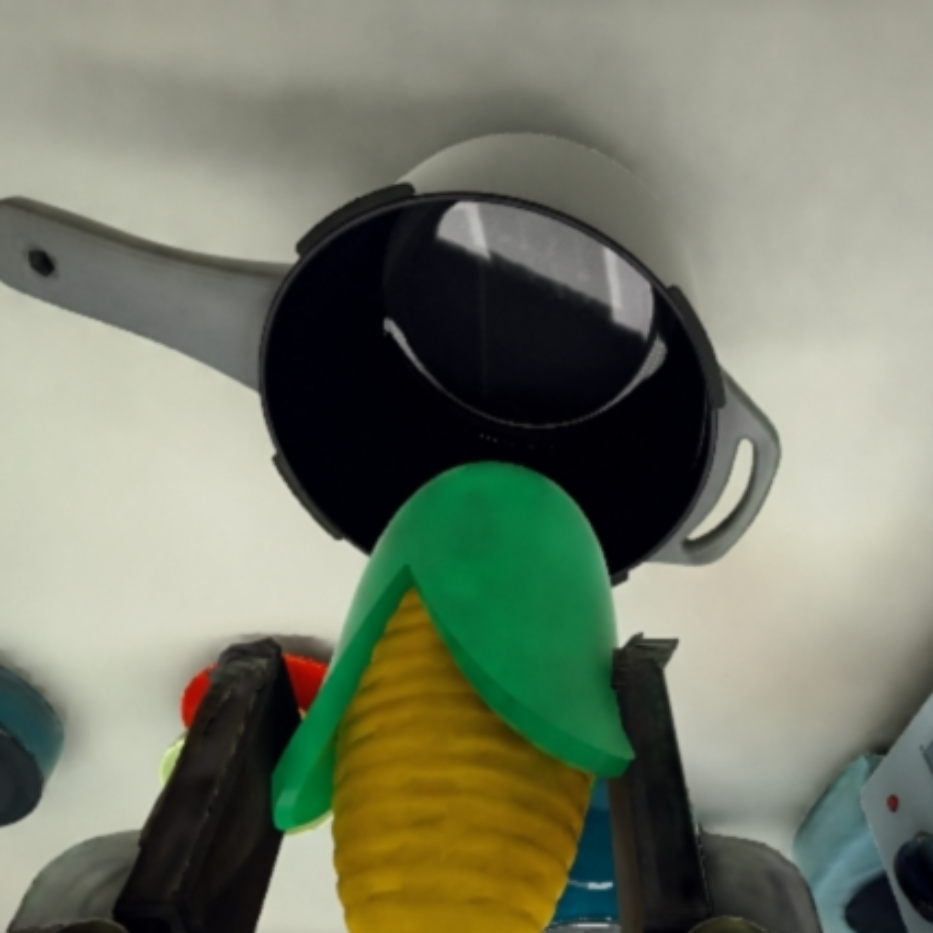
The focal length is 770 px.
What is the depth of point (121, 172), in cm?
23.5
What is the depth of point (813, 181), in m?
0.237
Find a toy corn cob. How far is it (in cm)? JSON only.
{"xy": [402, 743], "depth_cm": 9.6}
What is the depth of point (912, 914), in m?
0.319
